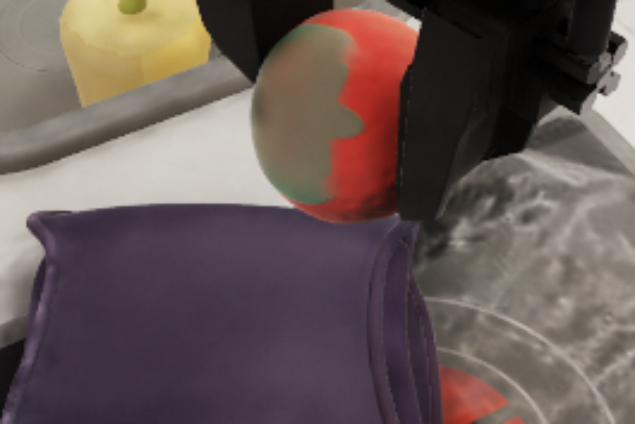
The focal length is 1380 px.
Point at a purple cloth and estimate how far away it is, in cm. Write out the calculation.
Pixel: (176, 355)
Edges: (9, 391), (442, 421)
Apparent size = √((442 - 9)² + (421 - 391)²) = 434 px
Real size ≈ 9.8 cm
Depth = focal length × real size / apparent size = 1380 × 9.8 / 434 = 31.2 cm
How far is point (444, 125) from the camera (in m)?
0.217
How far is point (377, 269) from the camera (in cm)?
32.6
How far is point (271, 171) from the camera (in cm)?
25.6
